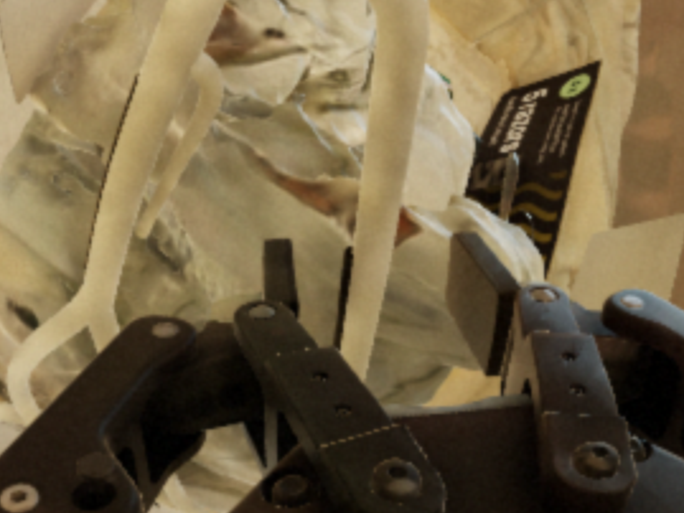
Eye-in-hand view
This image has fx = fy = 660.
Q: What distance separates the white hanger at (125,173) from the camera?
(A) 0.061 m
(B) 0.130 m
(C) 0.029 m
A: B
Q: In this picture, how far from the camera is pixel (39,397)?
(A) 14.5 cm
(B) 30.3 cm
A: B
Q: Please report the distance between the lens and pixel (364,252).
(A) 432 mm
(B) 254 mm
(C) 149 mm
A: C
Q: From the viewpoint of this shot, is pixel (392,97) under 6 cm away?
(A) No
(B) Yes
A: A
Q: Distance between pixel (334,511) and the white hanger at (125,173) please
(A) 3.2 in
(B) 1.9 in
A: A
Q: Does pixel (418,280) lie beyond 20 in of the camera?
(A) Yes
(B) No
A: B
